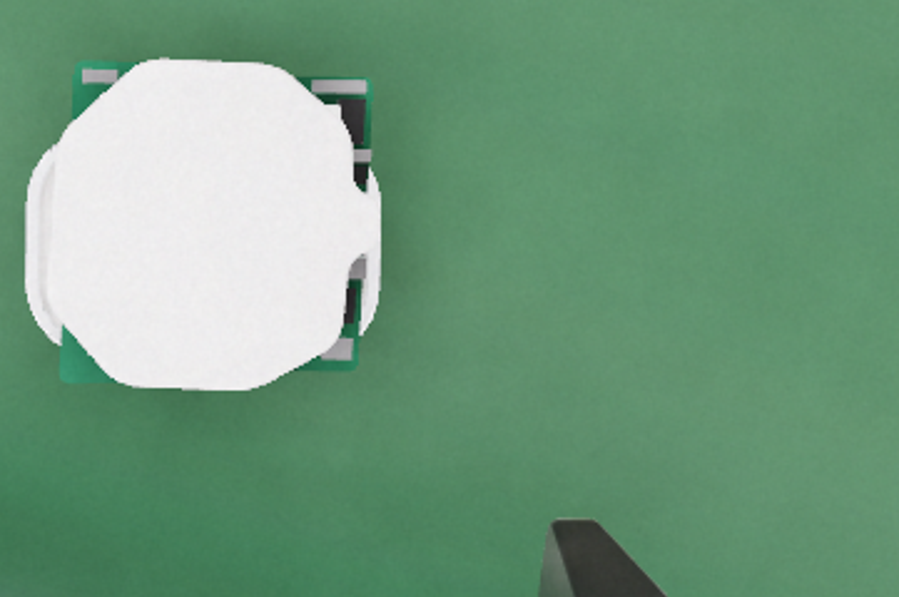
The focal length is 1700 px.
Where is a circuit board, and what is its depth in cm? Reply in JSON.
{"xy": [188, 262], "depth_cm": 19.2}
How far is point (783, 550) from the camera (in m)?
0.250
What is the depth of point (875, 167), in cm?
24.9
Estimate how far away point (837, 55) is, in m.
0.248
